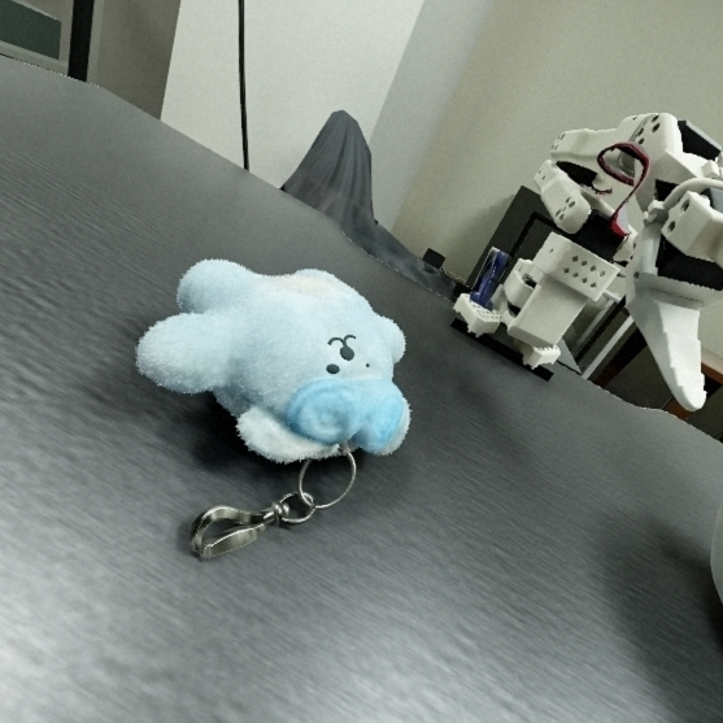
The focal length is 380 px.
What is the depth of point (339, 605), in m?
0.100
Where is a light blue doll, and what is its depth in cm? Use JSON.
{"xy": [325, 387], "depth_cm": 11.3}
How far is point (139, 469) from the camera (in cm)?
10.5
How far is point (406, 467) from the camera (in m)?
0.156
